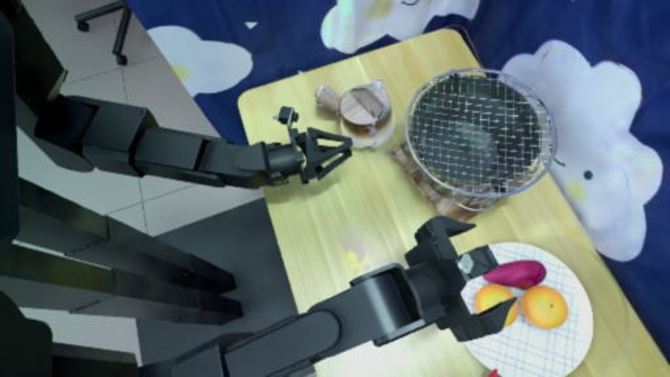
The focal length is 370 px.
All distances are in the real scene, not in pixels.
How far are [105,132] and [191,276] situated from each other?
455mm

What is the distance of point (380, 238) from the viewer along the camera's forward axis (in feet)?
2.516

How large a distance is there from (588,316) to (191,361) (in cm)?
68.6

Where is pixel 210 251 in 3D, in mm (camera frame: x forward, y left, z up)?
(1275, 434, -220)

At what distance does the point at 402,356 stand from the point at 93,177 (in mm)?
1645

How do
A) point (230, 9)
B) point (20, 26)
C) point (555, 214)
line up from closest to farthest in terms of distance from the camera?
point (20, 26)
point (230, 9)
point (555, 214)

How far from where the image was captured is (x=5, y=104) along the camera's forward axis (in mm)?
291

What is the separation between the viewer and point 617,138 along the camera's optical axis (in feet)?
2.012

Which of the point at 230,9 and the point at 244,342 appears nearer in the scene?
the point at 244,342

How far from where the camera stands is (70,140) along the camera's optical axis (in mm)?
597

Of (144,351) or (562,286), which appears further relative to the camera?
(144,351)

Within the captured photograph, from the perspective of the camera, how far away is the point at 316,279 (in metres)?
0.743

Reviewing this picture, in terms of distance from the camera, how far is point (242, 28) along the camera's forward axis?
0.766 metres

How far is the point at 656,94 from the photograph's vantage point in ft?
1.771

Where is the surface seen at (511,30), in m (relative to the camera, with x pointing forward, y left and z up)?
(0.788, -0.378, 0.338)

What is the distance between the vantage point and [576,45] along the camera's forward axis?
653mm

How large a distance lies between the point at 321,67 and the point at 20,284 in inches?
29.22

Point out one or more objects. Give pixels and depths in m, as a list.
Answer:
- orange (550, 304): 0.642 m
- sweet potato (526, 276): 0.664 m
- wooden teapot lid (364, 107): 0.741 m
